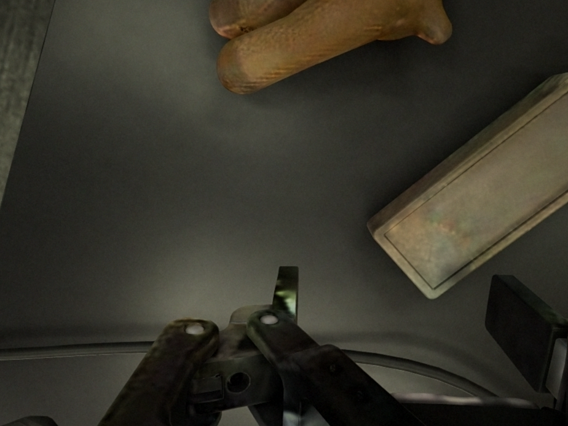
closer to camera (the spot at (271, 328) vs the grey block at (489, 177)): the spot at (271, 328)
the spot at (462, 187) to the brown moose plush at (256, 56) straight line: 12 cm
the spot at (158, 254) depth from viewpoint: 27 cm
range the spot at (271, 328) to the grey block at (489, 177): 16 cm
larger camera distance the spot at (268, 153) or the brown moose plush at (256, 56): the spot at (268, 153)
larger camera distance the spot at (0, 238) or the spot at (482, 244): the spot at (0, 238)
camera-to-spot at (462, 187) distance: 23 cm
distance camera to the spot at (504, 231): 23 cm
